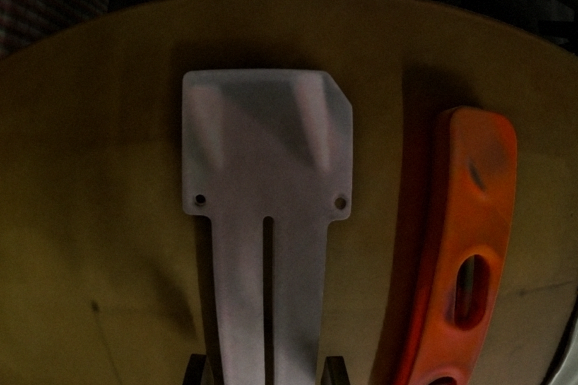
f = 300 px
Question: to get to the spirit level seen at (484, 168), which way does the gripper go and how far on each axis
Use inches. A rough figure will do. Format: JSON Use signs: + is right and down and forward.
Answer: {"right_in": 3, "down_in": -3, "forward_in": 1}

